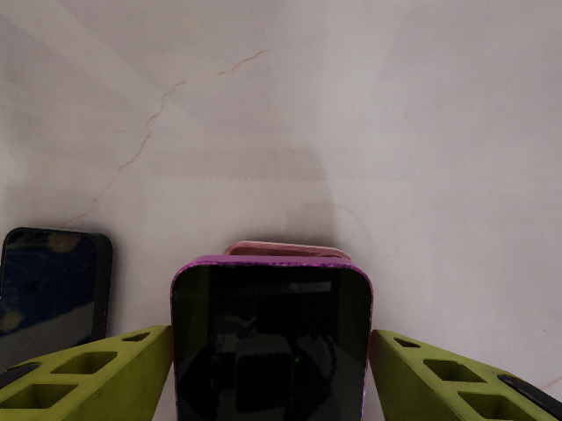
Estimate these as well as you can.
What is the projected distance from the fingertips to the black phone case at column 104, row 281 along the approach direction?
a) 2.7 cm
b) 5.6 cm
b)
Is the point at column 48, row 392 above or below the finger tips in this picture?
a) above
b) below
b)
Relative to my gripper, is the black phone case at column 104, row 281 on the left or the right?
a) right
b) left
b)
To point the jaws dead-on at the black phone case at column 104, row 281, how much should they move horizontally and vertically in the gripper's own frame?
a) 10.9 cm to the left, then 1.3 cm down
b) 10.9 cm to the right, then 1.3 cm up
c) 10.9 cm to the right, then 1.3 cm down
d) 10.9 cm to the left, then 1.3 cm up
a)
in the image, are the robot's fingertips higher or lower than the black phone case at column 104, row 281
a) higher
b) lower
b)
